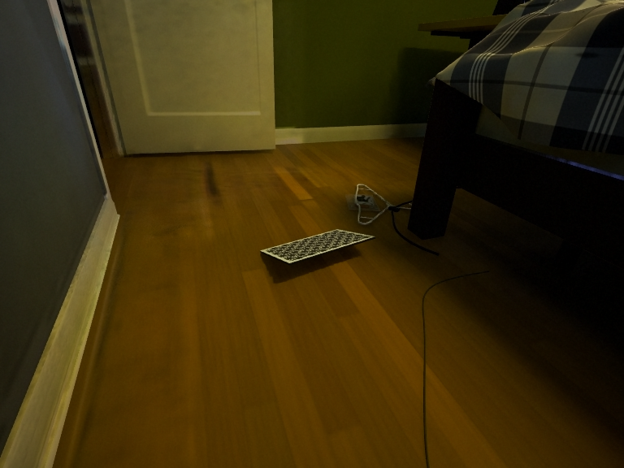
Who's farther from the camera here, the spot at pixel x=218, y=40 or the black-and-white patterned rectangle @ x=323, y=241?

The farther one is the spot at pixel x=218, y=40.

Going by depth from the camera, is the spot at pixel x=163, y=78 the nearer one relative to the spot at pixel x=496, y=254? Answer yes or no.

no

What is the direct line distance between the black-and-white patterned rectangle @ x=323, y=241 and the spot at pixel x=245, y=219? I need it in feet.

~1.2 feet

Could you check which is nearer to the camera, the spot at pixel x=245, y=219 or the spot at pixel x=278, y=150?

The spot at pixel x=245, y=219 is in front.

